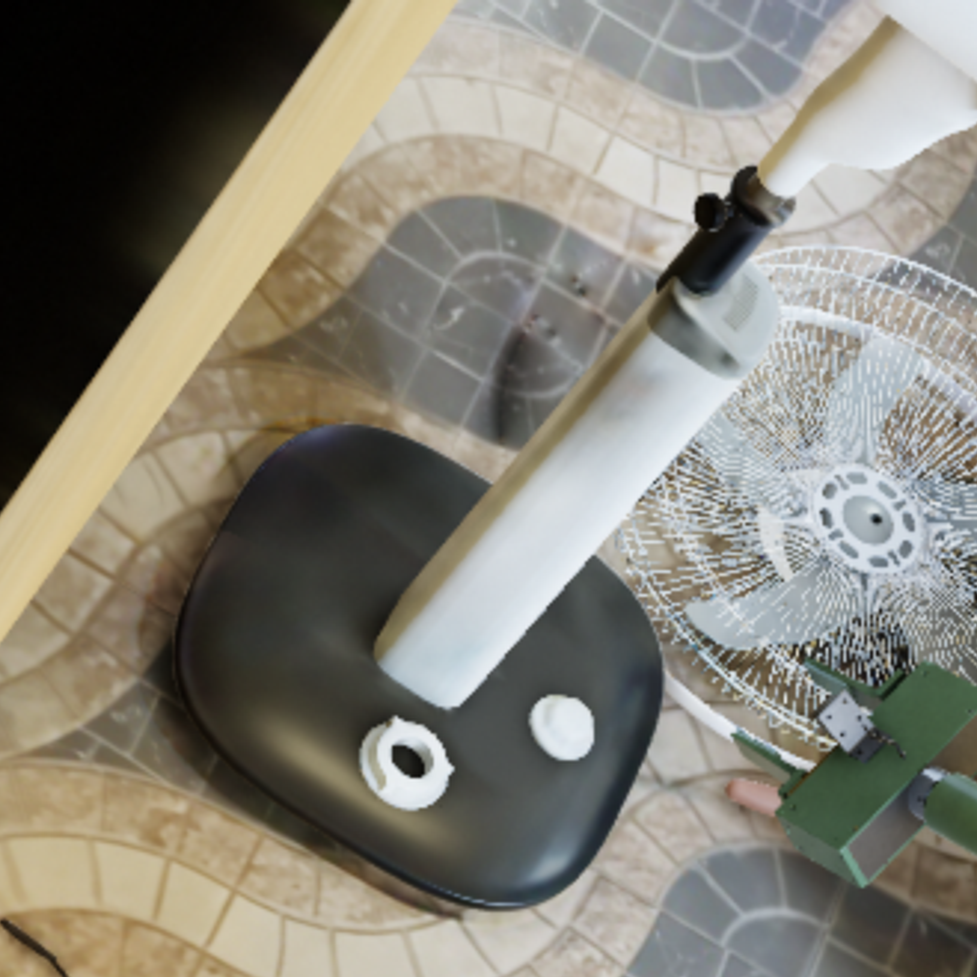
Q1. I need the width of the white plastic ring nut located at 414,794. Report lengths in cm. Tell me briefly.
A1. I'd say 7cm.

Q2. Between the white plastic ring nut located at 414,794 and the white wire fan cage located at 838,506, how far is it, in cm? Tell me briefly.
A2. ~47cm

